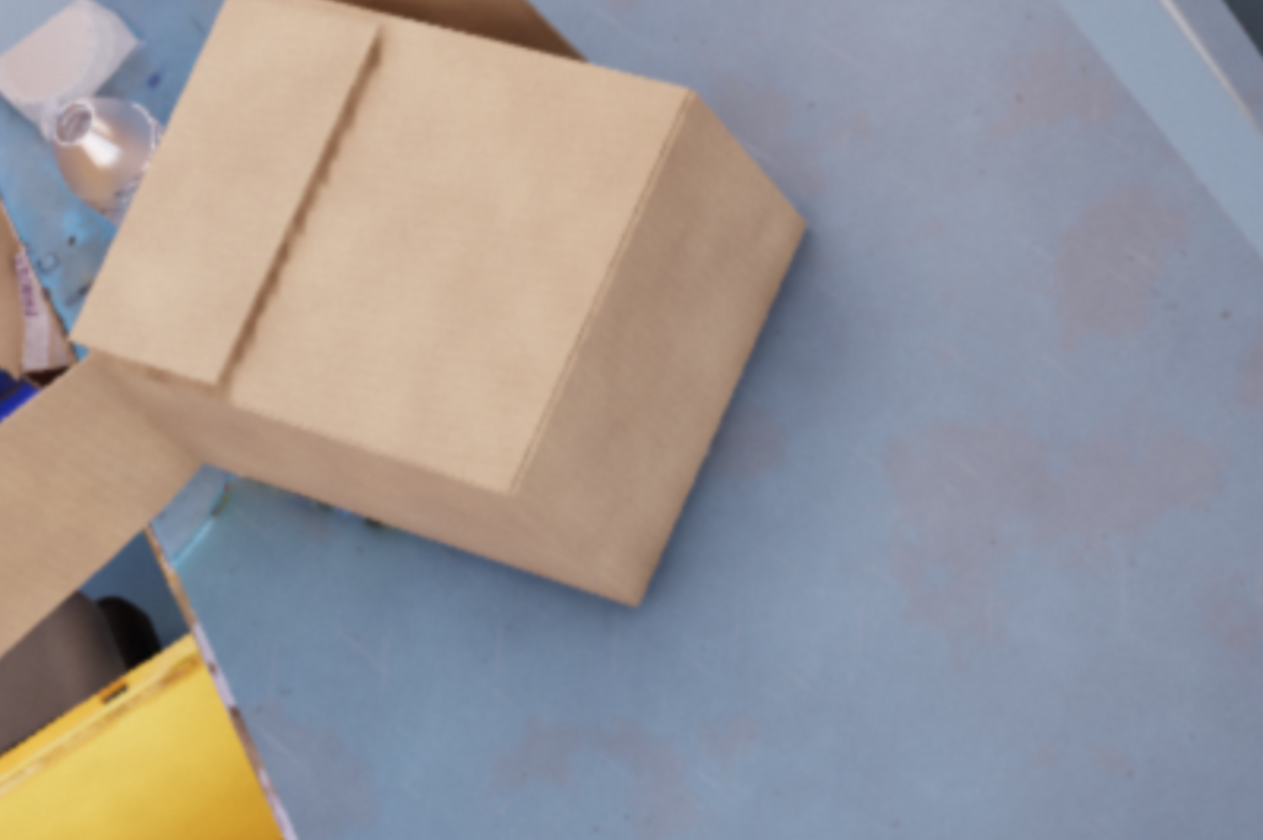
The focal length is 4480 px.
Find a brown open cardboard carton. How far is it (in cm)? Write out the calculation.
Location: (342, 244)
Endpoints: (121, 224), (645, 590)
Size in pixels = sqrt((645 - 121)^2 + (590 - 224)^2) = 639 px
Physical size: about 38.3 cm
Distance = focal length * physical size / size in pixels = 4480 * 38.3 / 639 = 268.5 cm
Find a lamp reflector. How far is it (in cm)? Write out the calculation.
Location: (102, 168)
Endpoints: (104, 98), (104, 201)
Size in pixels = 201 - 98 = 103 px
Physical size: about 6.6 cm
Distance = focal length * physical size / size in pixels = 4480 * 6.6 / 103 = 287.1 cm
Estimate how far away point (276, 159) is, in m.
2.657
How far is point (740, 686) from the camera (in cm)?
257.5
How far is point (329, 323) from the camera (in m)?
2.604
